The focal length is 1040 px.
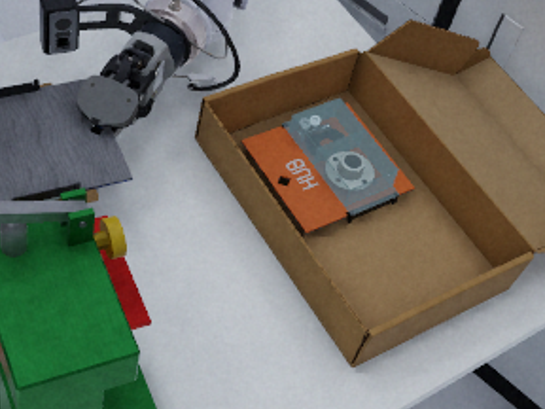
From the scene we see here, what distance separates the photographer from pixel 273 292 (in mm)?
1054

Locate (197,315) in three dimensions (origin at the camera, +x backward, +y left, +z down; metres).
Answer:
(-1.023, 0.073, 0.108)

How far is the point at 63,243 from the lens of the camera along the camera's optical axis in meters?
0.826

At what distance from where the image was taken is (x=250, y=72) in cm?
123.4

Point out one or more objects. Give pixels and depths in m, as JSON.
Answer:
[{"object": "green press", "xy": [4, 358], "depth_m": 0.766}, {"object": "flat rectangular panel", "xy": [6, 127], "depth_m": 1.018}, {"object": "brown cardboard box", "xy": [447, 237], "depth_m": 1.121}]

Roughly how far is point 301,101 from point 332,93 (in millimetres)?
44

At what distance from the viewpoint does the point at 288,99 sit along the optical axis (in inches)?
46.48

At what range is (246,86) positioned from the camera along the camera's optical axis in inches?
44.26

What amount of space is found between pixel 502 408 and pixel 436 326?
787 mm

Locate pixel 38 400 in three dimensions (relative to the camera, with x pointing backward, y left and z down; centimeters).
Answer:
(-77.1, 17.2, 14.4)

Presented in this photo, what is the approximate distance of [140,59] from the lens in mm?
1045

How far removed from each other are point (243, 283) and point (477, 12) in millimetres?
560

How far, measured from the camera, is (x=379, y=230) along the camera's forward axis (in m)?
1.114

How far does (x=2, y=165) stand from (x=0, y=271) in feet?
0.704

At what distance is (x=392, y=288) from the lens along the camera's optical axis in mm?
1071

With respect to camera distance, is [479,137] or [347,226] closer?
[347,226]
